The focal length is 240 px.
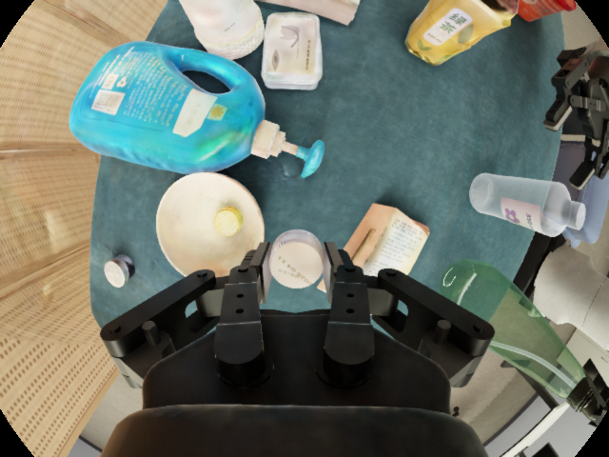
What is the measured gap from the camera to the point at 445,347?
0.07 m

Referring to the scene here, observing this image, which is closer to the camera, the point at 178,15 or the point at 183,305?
the point at 183,305

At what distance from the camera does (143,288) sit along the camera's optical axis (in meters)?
0.30

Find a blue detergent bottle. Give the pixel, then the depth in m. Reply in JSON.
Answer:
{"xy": [145, 128], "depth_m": 0.180}

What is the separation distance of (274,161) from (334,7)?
19.9 centimetres

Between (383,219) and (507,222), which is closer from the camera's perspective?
(383,219)

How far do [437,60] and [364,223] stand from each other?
0.23 m

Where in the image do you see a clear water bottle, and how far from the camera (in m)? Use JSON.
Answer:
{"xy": [547, 219], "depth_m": 0.147}

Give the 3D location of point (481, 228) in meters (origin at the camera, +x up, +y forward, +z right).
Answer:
(-0.001, 0.297, 0.264)

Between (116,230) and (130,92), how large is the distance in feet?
0.66

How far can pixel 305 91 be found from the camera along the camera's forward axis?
0.25 meters

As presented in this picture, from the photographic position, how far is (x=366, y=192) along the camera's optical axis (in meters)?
0.28

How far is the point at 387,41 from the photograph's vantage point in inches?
9.01

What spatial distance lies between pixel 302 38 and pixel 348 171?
161mm

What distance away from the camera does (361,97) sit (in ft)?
0.82

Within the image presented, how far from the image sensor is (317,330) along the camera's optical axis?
7.0 centimetres

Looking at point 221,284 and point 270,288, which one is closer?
point 221,284

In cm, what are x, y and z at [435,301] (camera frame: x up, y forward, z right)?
(-2.7, 7.9, 4.9)

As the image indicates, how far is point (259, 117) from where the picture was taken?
0.676ft
